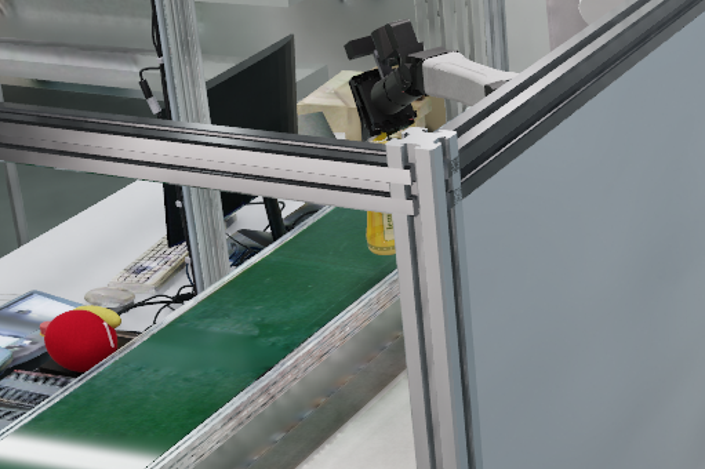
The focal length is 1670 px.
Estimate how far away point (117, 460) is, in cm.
236.8
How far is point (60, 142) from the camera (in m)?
1.381
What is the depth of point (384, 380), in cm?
295.1
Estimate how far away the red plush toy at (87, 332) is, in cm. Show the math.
Real size ≈ 14.3 cm
Endpoints: (52, 357), (116, 313)
Size in the image = √((116 - 52)² + (357 - 313)²) = 78 px
Distance from the camera = focal length × real size / size in the image = 1670 × 14.3 / 78 = 306.2 cm
